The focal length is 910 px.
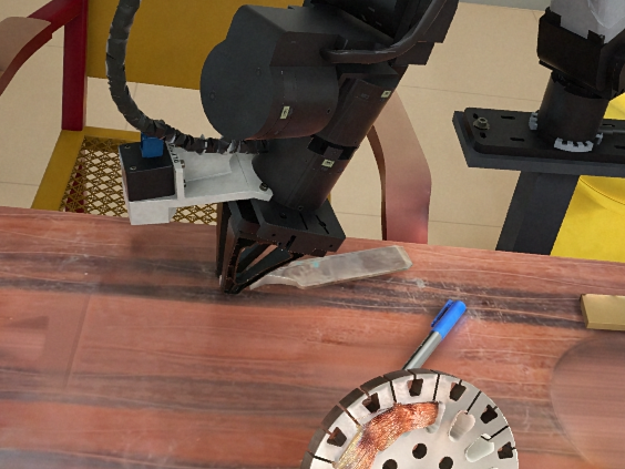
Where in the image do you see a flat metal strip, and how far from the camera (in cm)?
(612, 318), 70.5 cm

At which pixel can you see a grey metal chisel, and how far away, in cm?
(375,265), 70.7 cm

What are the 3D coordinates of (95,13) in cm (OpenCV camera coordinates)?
(-29.6, -30.2, 126.9)

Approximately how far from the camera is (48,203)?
119.0cm

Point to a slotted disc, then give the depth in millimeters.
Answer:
[360, 466], 465 millimeters

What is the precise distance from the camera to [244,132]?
511mm

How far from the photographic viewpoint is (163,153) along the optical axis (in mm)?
576

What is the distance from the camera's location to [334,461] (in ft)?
1.541

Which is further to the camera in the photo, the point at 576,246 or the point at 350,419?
the point at 576,246

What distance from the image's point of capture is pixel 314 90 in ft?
1.704

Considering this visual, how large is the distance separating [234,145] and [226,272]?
0.350ft

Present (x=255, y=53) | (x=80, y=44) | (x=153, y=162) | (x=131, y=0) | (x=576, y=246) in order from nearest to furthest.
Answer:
(x=131, y=0)
(x=255, y=53)
(x=153, y=162)
(x=80, y=44)
(x=576, y=246)

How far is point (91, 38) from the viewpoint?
1283 millimetres

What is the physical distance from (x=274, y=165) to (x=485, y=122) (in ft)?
1.175

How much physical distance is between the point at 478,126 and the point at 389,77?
1.098 ft

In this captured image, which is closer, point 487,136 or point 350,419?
point 350,419

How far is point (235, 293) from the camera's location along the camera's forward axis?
0.672 meters

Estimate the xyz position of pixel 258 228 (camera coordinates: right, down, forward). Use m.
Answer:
(-0.036, -0.004, 0.609)

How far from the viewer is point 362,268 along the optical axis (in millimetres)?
703

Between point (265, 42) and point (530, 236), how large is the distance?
545mm
